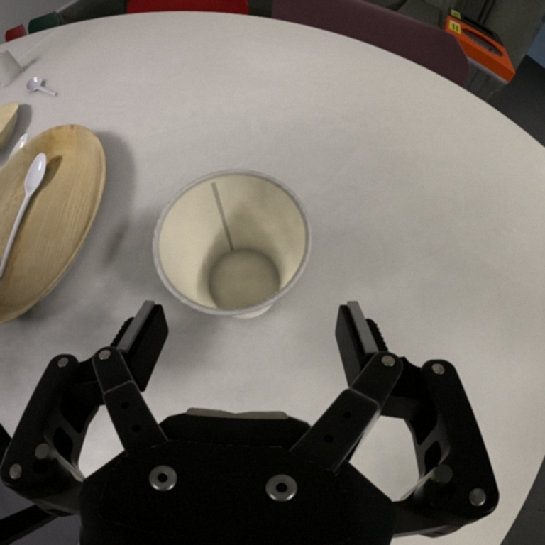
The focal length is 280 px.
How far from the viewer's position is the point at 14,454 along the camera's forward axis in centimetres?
4.5

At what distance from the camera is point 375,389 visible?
0.253 ft

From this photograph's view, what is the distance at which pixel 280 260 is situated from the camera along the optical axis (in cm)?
20.0

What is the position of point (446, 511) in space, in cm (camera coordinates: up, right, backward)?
(-5.7, 4.2, -4.0)

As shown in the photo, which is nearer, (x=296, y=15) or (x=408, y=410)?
(x=408, y=410)

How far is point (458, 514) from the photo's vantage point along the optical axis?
38 millimetres

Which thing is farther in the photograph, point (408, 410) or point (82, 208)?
point (82, 208)

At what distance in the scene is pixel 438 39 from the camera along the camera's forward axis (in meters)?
0.366

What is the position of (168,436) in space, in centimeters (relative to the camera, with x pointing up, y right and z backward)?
(-4.5, -2.9, -6.5)

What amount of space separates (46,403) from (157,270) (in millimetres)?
80

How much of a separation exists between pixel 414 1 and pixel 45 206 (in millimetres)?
1546

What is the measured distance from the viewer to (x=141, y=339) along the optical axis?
103mm

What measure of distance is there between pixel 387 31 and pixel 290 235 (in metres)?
0.622

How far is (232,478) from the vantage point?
4.8 cm

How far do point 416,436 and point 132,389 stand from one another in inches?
3.85

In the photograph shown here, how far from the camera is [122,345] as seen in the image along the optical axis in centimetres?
9.6

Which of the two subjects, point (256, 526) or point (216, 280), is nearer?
point (256, 526)
